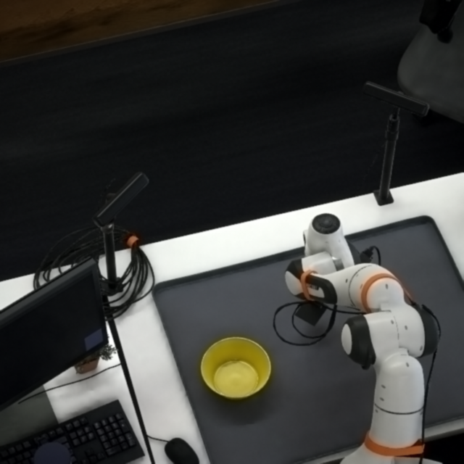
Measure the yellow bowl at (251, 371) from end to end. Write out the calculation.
Actual span: about 17.5 cm
Endpoints: (205, 382), (265, 352)
Span in pixels = sqrt((265 - 205)^2 + (382 - 352)^2) = 67 px
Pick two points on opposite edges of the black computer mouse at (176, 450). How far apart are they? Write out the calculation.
Actual span: about 7.5 cm
Endpoints: (164, 450), (194, 450)
Span in pixels = 194 - 164 = 30 px
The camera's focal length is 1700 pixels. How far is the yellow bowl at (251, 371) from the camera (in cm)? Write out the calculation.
Distance = focal length * actual span / span in pixels = 1700 * 17.5 / 67 = 444.0 cm
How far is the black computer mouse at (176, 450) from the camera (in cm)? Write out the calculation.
Distance = focal length * actual span / span in pixels = 1700 * 7.5 / 30 = 425.0 cm
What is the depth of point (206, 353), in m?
4.35
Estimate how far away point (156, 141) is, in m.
5.76
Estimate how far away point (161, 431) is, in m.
4.30
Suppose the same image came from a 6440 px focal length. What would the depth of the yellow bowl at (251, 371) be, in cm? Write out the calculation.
Distance = focal length * actual span / span in pixels = 6440 * 17.5 / 67 = 1682.1 cm
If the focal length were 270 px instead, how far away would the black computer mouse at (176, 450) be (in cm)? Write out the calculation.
Distance = focal length * actual span / span in pixels = 270 * 7.5 / 30 = 67.5 cm
